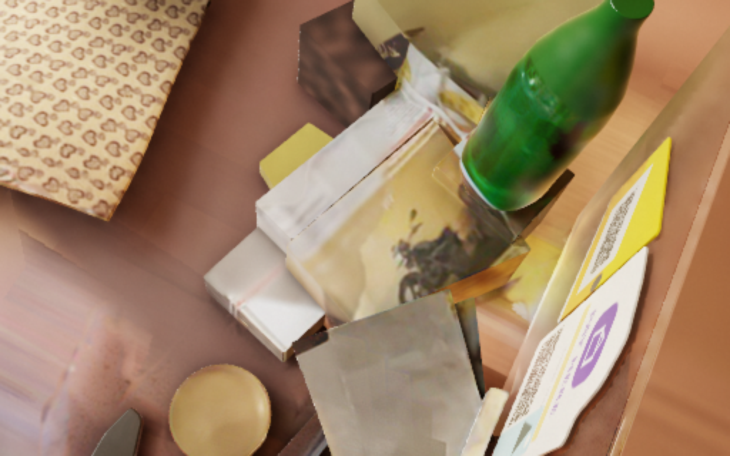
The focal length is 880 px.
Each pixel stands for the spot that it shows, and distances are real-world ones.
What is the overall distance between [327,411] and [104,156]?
300 mm

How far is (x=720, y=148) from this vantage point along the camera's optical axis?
0.42 m

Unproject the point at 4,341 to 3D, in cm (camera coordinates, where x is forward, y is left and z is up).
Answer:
(73.9, 30.3, -9.5)

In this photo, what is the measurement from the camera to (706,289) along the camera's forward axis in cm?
37.0

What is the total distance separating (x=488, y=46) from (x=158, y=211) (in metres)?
0.33

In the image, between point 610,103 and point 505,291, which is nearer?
point 610,103

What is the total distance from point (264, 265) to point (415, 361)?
17.4 cm

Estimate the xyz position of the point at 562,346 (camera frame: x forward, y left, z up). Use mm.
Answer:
(540, -121, -73)

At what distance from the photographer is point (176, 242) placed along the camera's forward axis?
786 mm

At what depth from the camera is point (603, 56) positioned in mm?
533

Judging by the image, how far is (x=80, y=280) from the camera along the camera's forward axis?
0.77 m

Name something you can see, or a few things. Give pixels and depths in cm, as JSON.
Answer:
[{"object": "green bottle", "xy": [568, 116], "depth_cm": 56.9}, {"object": "dark packet", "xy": [344, 93], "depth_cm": 79.2}, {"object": "round lid", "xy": [230, 406], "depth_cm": 71.1}, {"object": "flat carton", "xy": [273, 217], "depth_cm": 71.2}, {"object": "white card", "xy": [582, 354], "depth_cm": 47.2}, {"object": "small white carton", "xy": [291, 318], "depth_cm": 72.9}]

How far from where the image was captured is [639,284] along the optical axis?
0.42m

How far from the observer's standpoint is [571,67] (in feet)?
1.79

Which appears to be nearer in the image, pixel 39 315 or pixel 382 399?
pixel 382 399

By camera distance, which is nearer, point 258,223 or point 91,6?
point 258,223

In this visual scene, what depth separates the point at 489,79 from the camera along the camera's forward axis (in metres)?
0.70

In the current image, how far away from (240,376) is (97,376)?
0.12 metres
